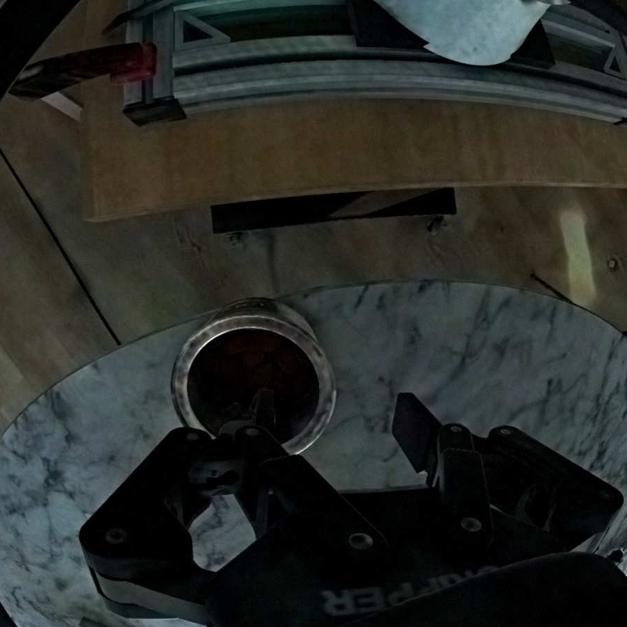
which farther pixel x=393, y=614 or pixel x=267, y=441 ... pixel x=267, y=441
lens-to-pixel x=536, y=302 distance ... 25.6 cm
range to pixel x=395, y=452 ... 26.6 cm
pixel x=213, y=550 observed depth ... 27.1 cm
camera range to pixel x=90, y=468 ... 24.8 cm
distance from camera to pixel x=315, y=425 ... 19.0 cm
